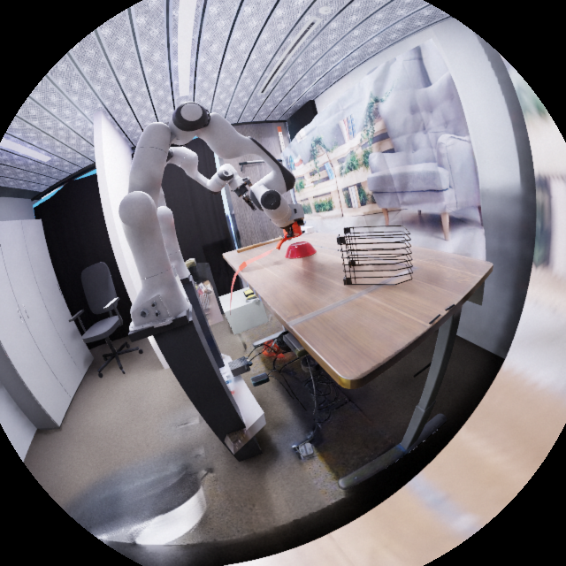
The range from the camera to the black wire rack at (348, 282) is 616 mm.
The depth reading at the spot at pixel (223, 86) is 1358 mm.
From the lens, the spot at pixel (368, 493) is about 588 mm away.
